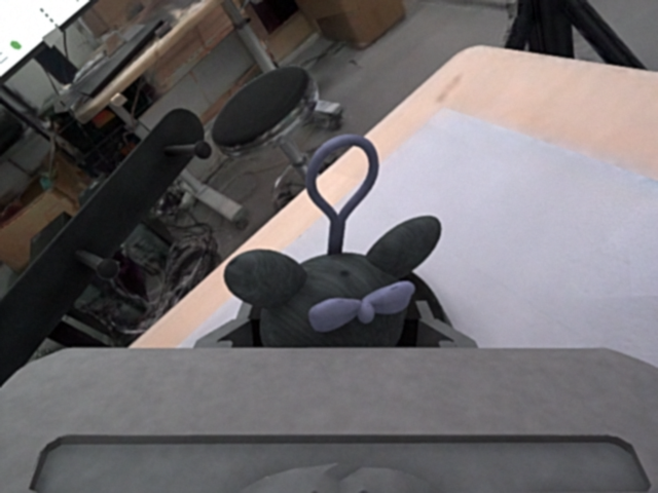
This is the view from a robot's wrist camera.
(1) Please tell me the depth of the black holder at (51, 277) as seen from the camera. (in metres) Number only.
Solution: 0.189
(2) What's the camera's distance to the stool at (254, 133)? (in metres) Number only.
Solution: 1.033
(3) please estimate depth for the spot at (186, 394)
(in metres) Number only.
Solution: 0.119
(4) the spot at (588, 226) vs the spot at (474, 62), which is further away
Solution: spot at (474, 62)
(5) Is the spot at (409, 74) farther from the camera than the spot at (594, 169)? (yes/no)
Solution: Yes
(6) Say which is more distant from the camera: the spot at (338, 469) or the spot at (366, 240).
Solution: spot at (366, 240)
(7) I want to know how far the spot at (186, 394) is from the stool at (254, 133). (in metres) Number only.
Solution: 0.978
